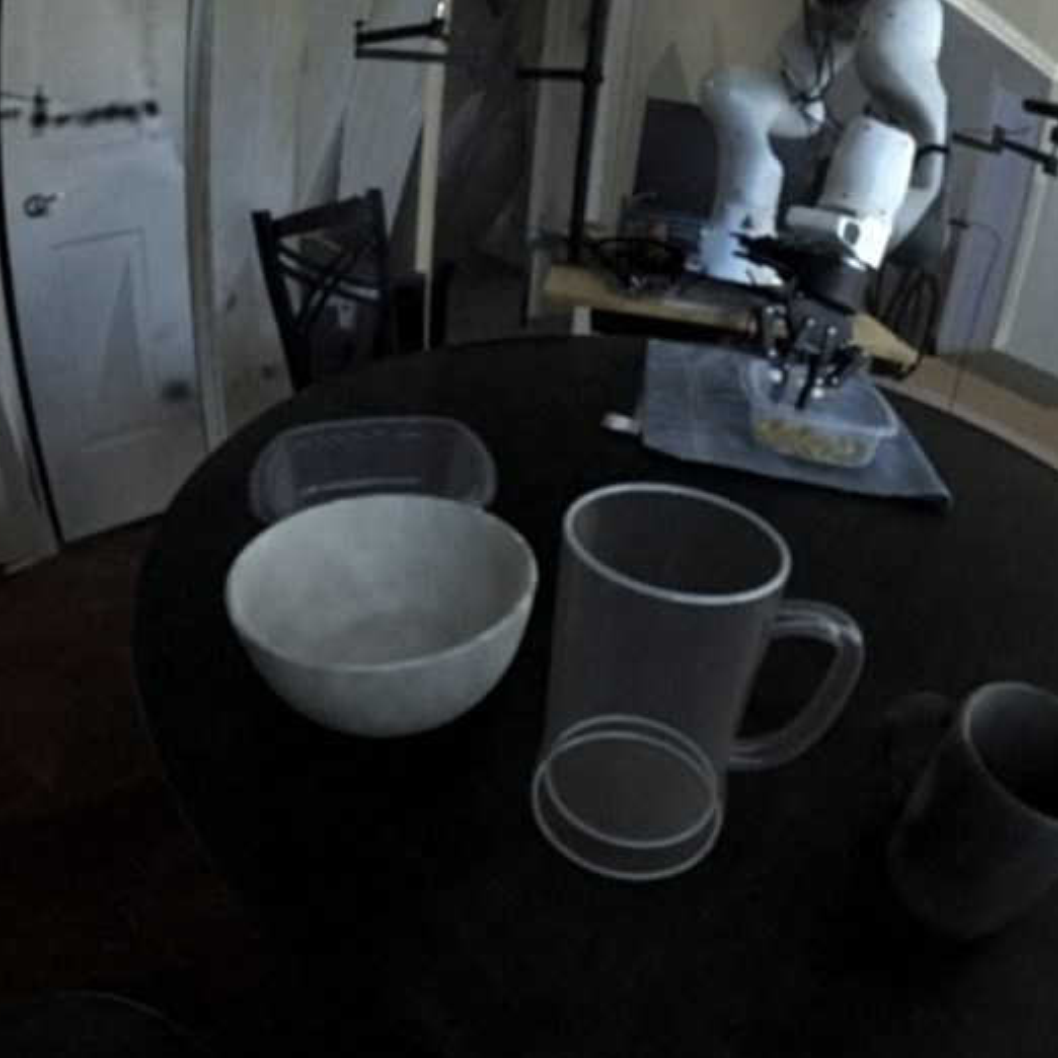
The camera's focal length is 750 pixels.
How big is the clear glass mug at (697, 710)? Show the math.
True size ~ 16.9 cm
Edge pixels: (679, 871), (723, 498)
Size in pixels = sqrt((723 - 679)**2 + (871 - 498)**2) = 376 px
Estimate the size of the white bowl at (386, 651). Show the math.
True size ~ 14.4 cm
Edge pixels: (229, 616), (529, 616)
Size in pixels = 529 - 229 = 300 px
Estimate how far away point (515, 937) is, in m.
0.301
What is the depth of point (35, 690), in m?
1.323
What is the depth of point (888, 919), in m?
0.320
